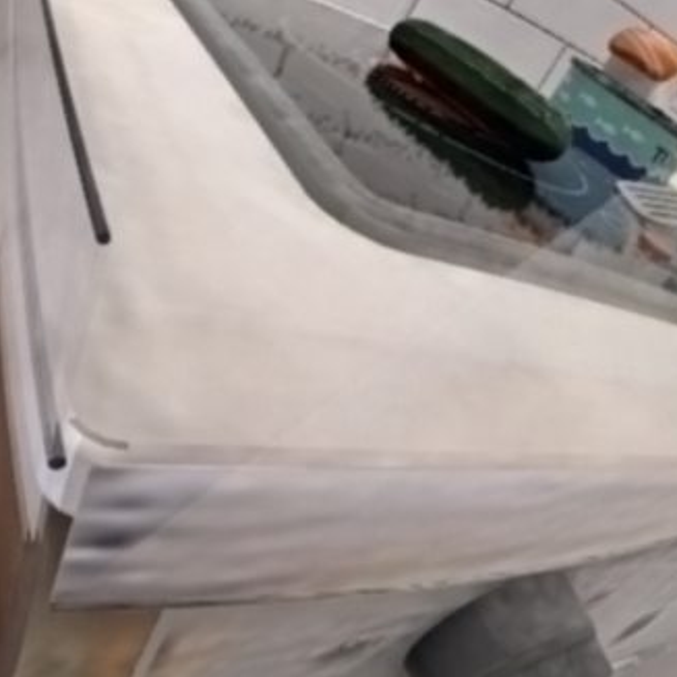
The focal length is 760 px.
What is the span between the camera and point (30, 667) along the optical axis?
0.304 feet

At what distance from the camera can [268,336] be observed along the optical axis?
0.275ft

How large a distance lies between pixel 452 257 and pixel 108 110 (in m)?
0.062

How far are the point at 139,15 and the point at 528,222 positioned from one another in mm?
106

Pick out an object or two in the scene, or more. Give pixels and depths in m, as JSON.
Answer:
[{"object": "green cucumber", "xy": [419, 48], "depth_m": 0.226}]

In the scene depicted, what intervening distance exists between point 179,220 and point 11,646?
63mm

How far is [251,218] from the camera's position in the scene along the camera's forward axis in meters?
0.106

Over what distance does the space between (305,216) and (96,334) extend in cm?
5.1

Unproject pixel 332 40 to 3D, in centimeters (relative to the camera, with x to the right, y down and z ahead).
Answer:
(-0.3, -9.3, 22.5)

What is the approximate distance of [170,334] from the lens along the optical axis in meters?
0.076

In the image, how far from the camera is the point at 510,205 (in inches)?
6.31

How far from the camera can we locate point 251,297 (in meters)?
0.089

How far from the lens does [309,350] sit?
8.5 centimetres

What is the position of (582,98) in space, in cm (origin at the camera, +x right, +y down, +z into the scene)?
(9.7, -9.9, 28.5)

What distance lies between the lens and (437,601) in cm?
12.9
